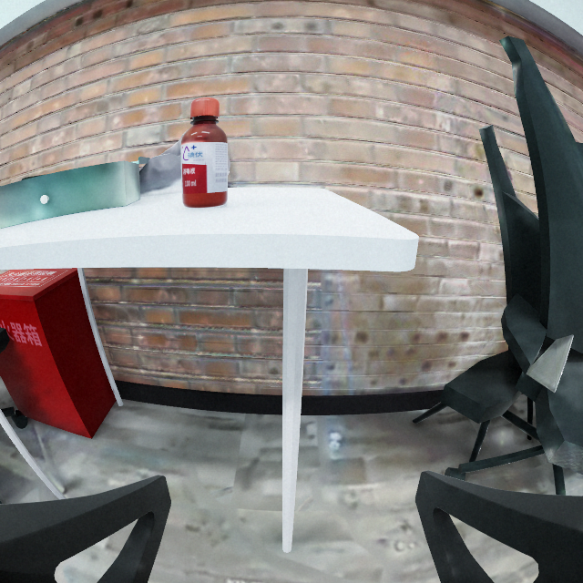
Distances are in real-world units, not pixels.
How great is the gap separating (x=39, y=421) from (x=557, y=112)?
1744 mm

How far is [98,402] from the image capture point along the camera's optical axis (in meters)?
0.86

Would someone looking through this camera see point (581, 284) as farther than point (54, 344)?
No

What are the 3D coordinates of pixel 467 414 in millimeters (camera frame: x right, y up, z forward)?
(473, -329, 652)

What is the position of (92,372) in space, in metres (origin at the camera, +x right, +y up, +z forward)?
(-0.688, -0.279, 0.840)

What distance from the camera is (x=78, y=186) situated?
1.007 feet

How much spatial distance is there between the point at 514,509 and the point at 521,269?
795mm

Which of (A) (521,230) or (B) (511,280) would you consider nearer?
(A) (521,230)

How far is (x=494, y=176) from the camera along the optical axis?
500 mm

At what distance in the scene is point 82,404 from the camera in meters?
0.76

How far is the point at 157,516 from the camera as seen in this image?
7.1 centimetres

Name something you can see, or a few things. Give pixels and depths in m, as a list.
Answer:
- small red bottle (211, 188): 0.260 m
- dark green box (72, 195): 0.308 m

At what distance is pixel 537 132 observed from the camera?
33.9 centimetres

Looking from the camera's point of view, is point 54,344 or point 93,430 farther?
point 93,430

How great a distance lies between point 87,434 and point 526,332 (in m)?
1.32

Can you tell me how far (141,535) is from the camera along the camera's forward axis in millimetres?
63

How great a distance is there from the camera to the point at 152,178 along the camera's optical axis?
0.52 metres

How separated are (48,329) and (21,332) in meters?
0.12
